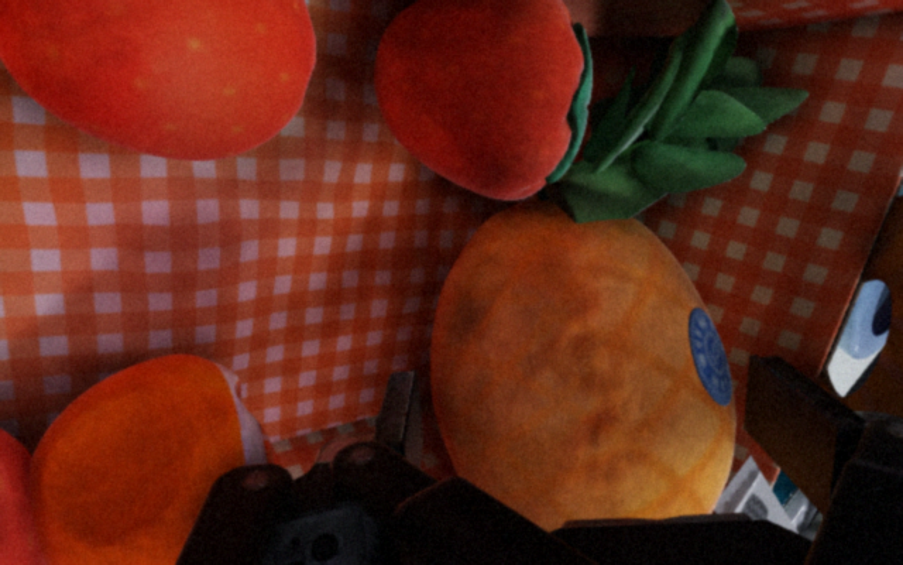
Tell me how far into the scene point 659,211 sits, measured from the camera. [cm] 18.8 centimeters.
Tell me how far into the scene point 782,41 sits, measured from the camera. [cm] 15.8 centimeters.
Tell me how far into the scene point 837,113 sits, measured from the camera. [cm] 15.3 centimeters.
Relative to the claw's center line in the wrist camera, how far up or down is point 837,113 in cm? Up by 7.2 centimeters.
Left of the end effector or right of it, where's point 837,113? Right.
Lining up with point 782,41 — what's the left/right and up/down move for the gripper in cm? Right by 5.4 centimeters, up by 9.1 centimeters.
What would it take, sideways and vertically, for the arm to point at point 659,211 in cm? Right by 3.2 centimeters, up by 4.3 centimeters.
